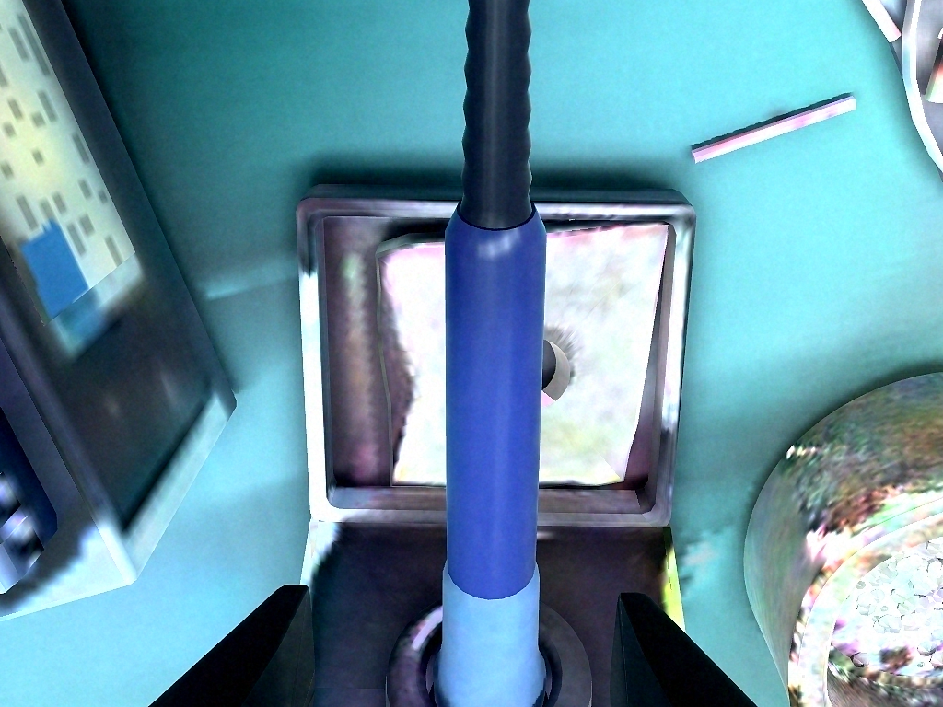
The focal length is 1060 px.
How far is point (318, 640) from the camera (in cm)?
23.1
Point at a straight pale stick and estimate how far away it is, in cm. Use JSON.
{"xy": [889, 23], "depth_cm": 22.2}
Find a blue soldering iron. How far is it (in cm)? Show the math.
Pixel: (494, 329)
Endpoints: (445, 353), (543, 353)
Size in pixels = 543 − 445 = 98 px
True size ≈ 1.5 cm
Depth = focal length × true size ÷ size in pixels = 1060 × 1.5 ÷ 98 = 16.2 cm
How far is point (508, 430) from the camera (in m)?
0.164
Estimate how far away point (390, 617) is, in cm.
23.5
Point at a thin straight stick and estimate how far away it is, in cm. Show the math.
Pixel: (730, 144)
Endpoints: (692, 157), (855, 101)
Size in pixels = √((855 − 692)² + (157 − 101)²) = 172 px
True size ≈ 3.7 cm
Depth = focal length × true size ÷ size in pixels = 1060 × 3.7 ÷ 172 = 22.8 cm
